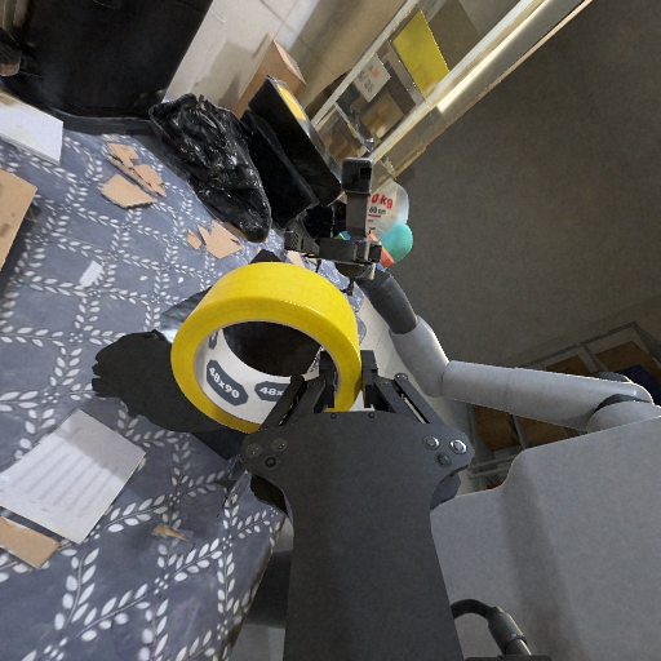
In this image, the depth of the black box at (276, 101) is roughly 25.6 inches.
Between the yellow tape roll at (251, 398) and the crumpled black bag at (195, 138), the one more in the foreground is the yellow tape roll.
Looking through the camera, the white note at (62, 488) is about 10.3 inches away.
Pixel (491, 532) appears at a camera distance of 14.3 inches.
The Euclidean distance from the white note at (62, 488) to pixel (491, 532) measures 18.7 inches.
Pixel (296, 351) sits deeper in the scene than pixel (603, 564), by 6.2 inches.
The depth at pixel (102, 469) is 11.3 inches.
